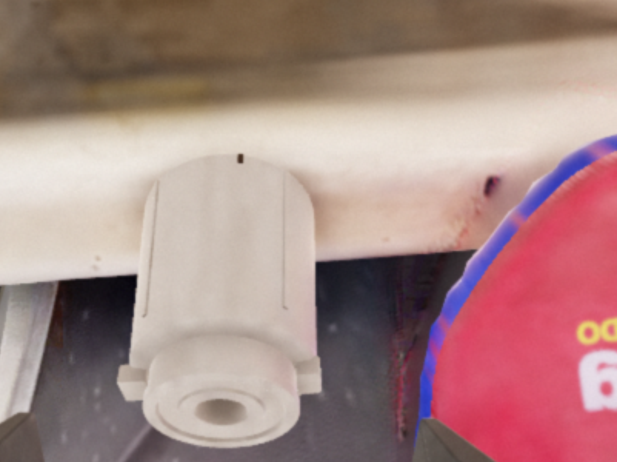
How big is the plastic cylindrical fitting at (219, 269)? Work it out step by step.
Actual size ≈ 7.3 cm
Opposite edges: (219, 154), (219, 448)
Size in the image = 448 - 154 = 294 px
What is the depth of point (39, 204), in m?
0.18
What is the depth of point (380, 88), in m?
0.17
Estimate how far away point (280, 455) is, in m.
0.20
